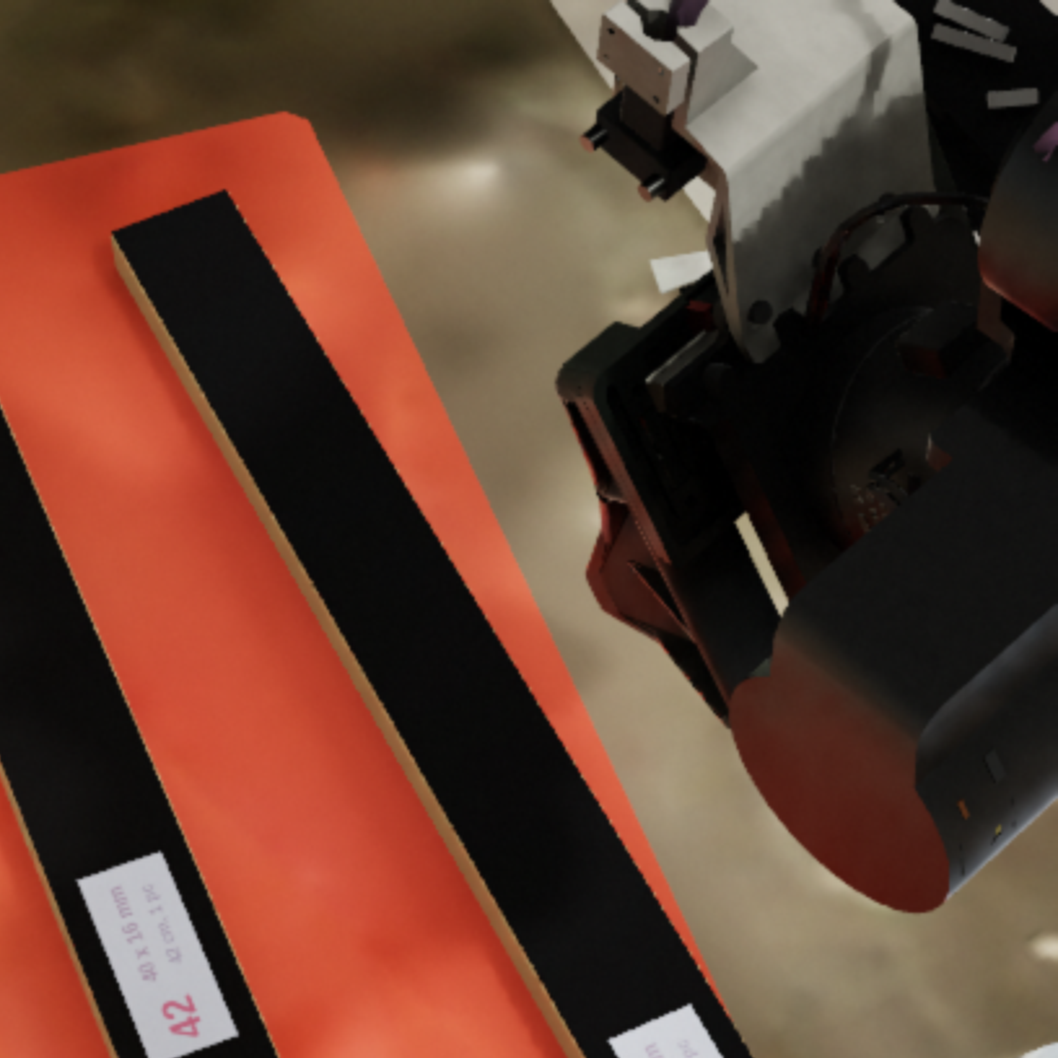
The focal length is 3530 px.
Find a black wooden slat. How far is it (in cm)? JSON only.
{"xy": [364, 551], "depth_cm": 101.6}
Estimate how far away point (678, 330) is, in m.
0.755
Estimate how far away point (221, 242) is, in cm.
108.9
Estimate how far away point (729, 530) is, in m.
0.779
